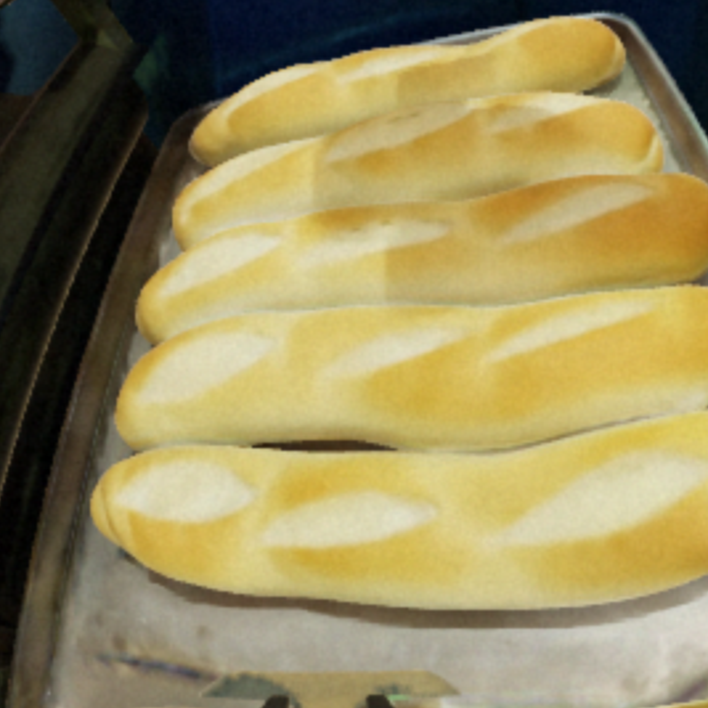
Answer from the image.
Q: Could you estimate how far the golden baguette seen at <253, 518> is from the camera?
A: 245 mm
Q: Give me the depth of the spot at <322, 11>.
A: 479 mm
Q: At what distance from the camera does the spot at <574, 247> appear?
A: 260 mm
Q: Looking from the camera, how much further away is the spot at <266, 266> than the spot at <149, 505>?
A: 52 mm
